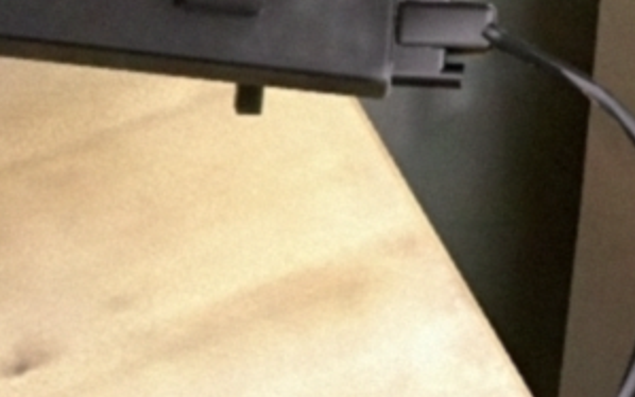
[request] What's the depth of pixel x=472, y=211 in this frame (metres)? A rough figure will do. Reply in plain English.
[reply] That's 2.1 metres.
[request] the camera and pixel x=285, y=177 less than 0.57 metres apart? Reply YES or NO.
[reply] NO
[request] How far from pixel x=241, y=52 is pixel x=629, y=393 (metres)? A rough figure will do. Reply in plain English.
[reply] 0.1 metres
[request] camera to pixel x=241, y=52 distance pls
(Unit: metres) A rough figure will do. Reply in plain English.
[reply] It's roughly 1.1 metres from the lens.
[request] How far into the scene is pixel x=149, y=113, counting from the camera (metres)? A rough figure will do. Reply in plain English.
[reply] Close to 1.4 metres.
